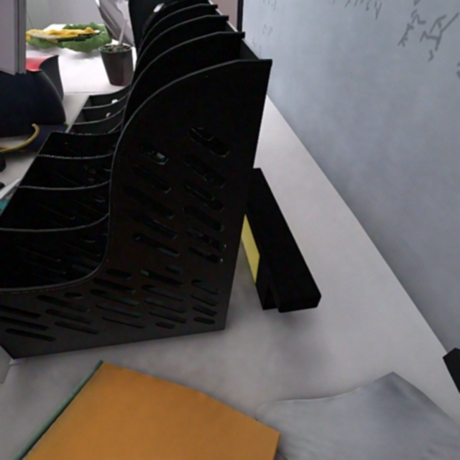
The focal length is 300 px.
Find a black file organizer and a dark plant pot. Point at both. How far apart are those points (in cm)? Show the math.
Black file organizer: pixel (209, 79), depth ≈ 17.0 cm
Dark plant pot: pixel (116, 70), depth ≈ 99.9 cm
Difference in the image plane ≈ 58.7 cm
Depth difference = 99.9 − 17.0 = 82.9 cm
Total distance = √(difference in the image plane² + depth difference²) = √(58.7² + 82.9²) = 101.6 cm
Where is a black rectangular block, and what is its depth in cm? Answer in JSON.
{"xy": [279, 251], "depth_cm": 36.1}
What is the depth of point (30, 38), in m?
1.334
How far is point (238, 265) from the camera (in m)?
0.463
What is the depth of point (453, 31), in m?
0.332
